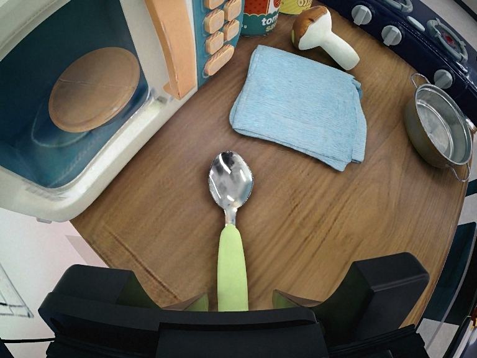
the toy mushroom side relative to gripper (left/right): Right.
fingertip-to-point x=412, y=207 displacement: Right by 0.17 m / up by 0.03 m / forward by 0.05 m.
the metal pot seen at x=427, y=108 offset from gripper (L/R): Right by 0.24 m.
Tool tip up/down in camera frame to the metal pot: Up.
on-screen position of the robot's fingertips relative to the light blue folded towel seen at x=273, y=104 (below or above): Below.
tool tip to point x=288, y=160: 0.11 m.
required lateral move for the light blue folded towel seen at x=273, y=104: Right.
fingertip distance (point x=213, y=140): 0.12 m.
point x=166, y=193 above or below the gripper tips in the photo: Above.
